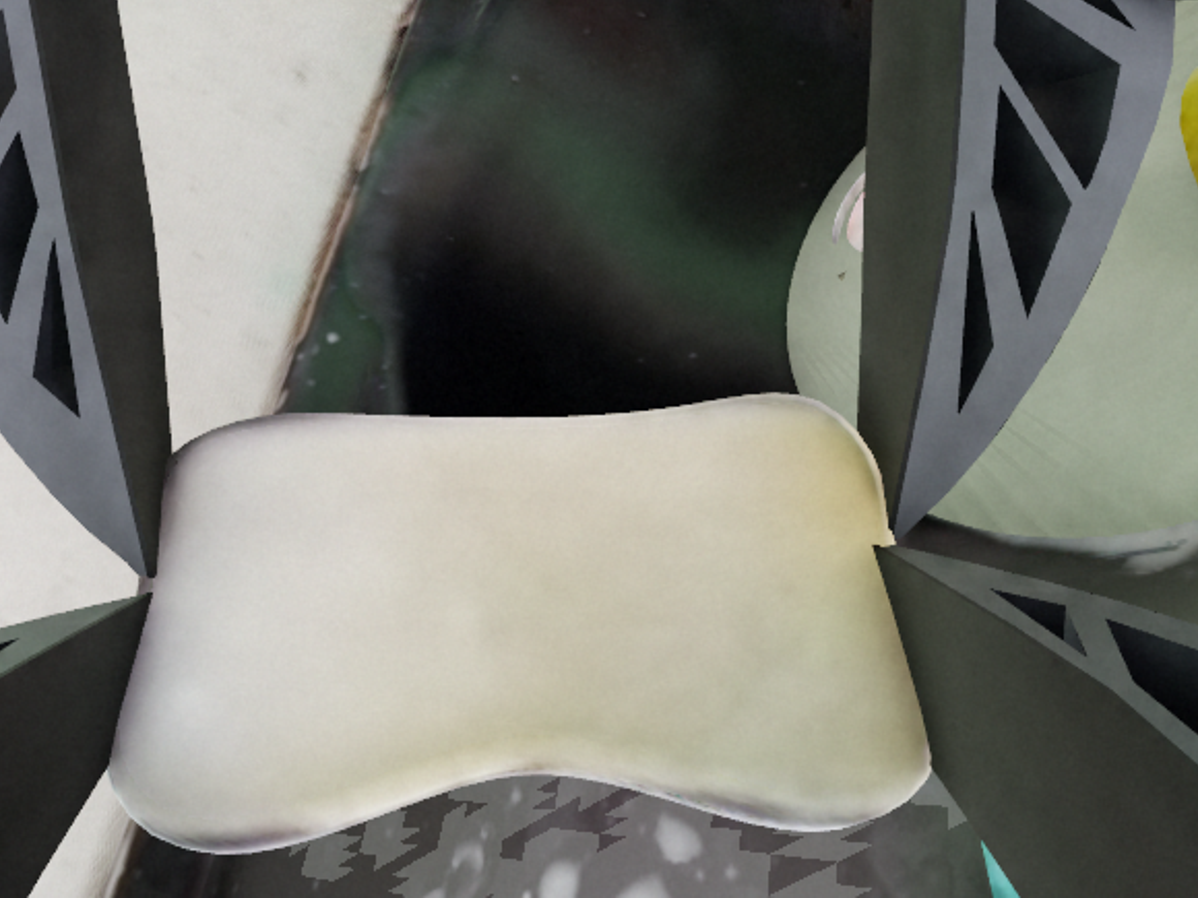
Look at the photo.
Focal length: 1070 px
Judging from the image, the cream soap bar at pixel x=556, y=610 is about 3 inches long.
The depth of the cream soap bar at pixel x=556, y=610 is 5 inches.
